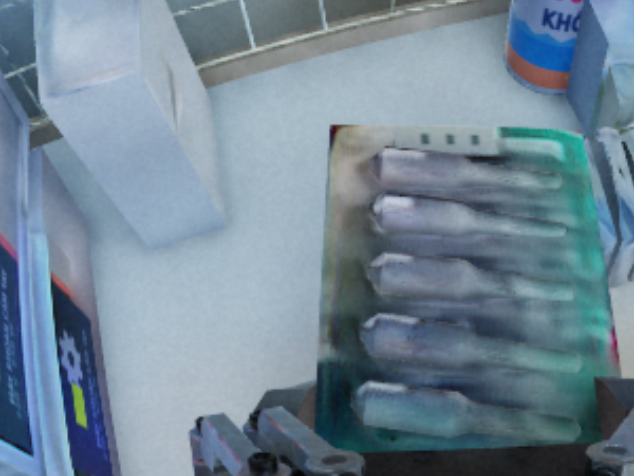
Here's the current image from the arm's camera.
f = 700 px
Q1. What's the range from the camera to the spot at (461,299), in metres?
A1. About 0.214 metres

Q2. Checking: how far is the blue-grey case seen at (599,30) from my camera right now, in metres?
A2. About 0.364 metres

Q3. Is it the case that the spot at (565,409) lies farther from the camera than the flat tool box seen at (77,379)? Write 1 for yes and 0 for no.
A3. 0

